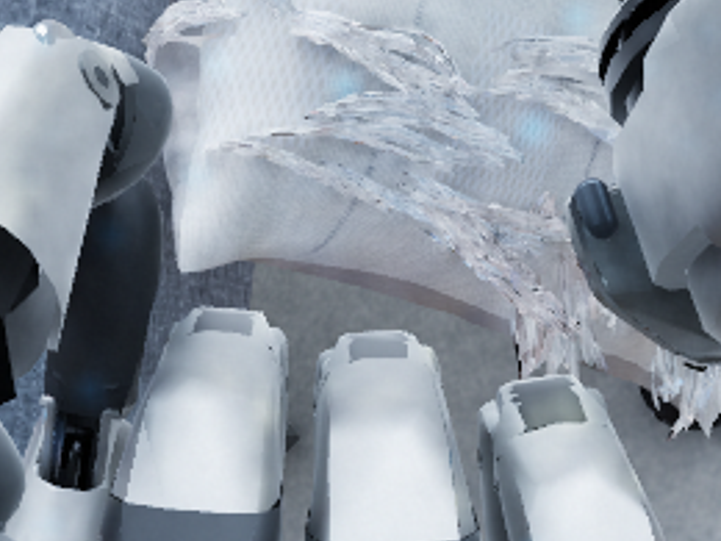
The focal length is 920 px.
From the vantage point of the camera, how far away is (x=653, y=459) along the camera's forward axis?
0.56 meters

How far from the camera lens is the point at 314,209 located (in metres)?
0.26

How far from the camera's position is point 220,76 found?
265mm

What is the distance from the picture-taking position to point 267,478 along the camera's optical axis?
67mm

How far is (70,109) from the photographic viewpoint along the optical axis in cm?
6.4

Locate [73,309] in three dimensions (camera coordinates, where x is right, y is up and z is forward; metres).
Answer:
(-0.033, -0.005, 0.103)

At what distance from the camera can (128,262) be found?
0.332ft

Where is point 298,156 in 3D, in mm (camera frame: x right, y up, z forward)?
(-17, 31, 250)

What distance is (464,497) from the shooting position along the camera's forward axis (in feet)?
0.22

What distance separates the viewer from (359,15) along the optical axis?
0.27 m

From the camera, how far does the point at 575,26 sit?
0.960 ft
